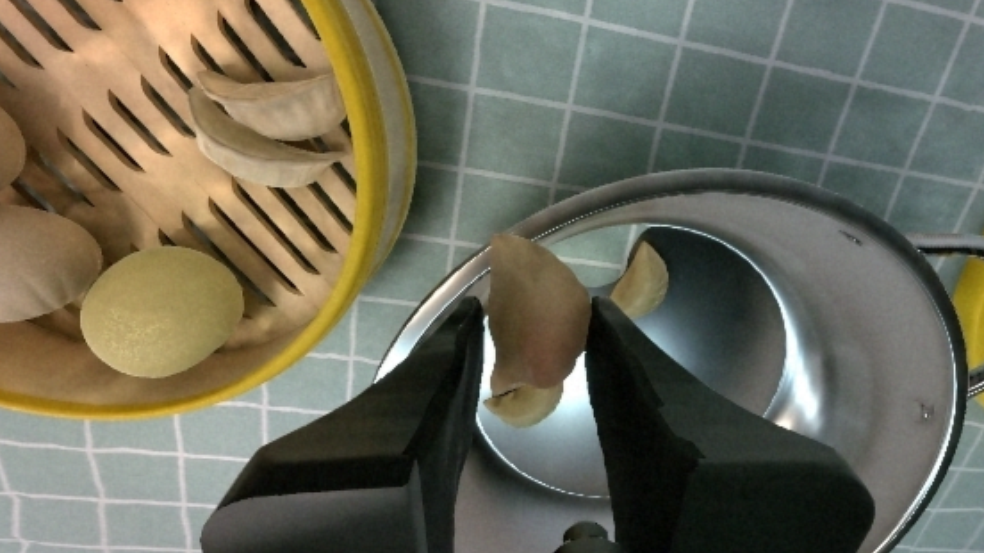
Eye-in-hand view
- Lining up with the bun at (20, 259) — what's the left/right and up/down move for the gripper?
[a] left 182 mm / up 1 mm [b] right 182 mm / up 1 mm
- a
- remaining TCP advance to the bun at (20, 259)?
[a] 57 mm [b] 82 mm [c] 118 mm [d] 40 mm
- d
- Is the yellow bun at (147, 305) still farther away than 90 mm along the line the tool tip is pointing?
[a] No [b] Yes
- a
- How far must I translate sideways so my jaws align with the yellow bun at (147, 305)?
[a] right 147 mm [b] left 147 mm
- b
